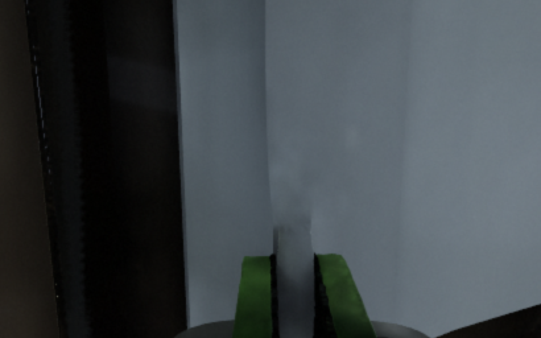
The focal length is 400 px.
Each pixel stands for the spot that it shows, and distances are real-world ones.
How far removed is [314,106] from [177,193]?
0.062 meters

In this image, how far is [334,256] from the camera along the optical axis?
99 millimetres

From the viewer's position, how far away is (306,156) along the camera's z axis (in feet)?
0.376

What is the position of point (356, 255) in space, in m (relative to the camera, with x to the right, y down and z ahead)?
(0.033, 0.033, 0.153)

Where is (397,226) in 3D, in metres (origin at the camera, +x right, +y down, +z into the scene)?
(0.055, 0.025, 0.173)

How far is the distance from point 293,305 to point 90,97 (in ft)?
0.287

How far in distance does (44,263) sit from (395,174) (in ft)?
0.447

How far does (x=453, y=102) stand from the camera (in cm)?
17.7

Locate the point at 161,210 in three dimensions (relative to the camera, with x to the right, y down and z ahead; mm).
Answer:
(-40, 15, 147)

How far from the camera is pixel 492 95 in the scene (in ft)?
0.615

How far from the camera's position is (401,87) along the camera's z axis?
0.524 feet

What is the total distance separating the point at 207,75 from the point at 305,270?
7.7cm

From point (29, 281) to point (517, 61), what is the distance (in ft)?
0.746

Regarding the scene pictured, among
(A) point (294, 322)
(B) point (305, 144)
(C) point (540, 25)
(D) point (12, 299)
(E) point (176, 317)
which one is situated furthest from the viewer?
(C) point (540, 25)

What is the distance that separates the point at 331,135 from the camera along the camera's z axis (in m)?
0.129

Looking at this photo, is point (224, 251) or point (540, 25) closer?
point (224, 251)

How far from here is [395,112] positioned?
0.521ft

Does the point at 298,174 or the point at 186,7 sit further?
the point at 186,7

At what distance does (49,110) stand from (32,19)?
23mm

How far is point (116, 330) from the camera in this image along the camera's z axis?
14.3 centimetres

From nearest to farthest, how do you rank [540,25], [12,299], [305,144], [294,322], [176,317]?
[294,322], [305,144], [12,299], [176,317], [540,25]

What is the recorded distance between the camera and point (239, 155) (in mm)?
147
